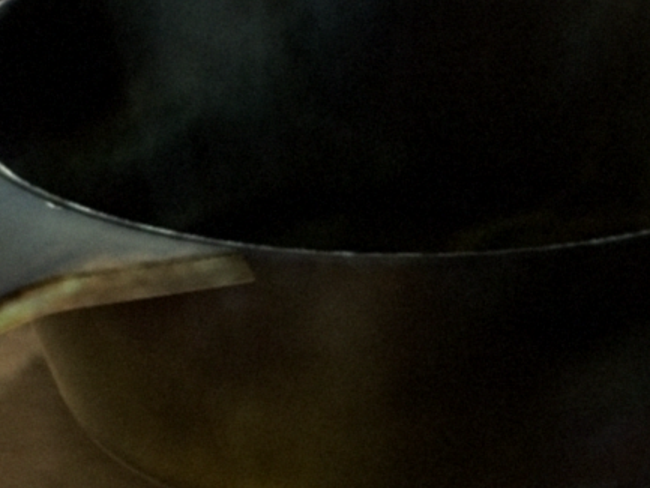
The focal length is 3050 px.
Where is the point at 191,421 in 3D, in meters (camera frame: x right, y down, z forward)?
(-0.012, 0.016, 0.268)

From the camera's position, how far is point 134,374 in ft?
0.883

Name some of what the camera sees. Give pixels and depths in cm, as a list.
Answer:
- black round container (436, 341): 25.4 cm

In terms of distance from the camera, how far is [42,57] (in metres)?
0.311

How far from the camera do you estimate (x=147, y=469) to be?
0.915 ft

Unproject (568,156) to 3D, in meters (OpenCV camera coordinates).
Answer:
(0.026, -0.009, 0.331)

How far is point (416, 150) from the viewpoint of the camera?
33.4 centimetres

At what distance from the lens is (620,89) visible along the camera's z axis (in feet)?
1.074

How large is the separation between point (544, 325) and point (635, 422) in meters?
0.017

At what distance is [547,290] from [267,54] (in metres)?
0.086

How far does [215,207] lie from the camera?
32.8 centimetres

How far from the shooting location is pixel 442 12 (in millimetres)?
333

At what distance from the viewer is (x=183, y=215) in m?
0.326
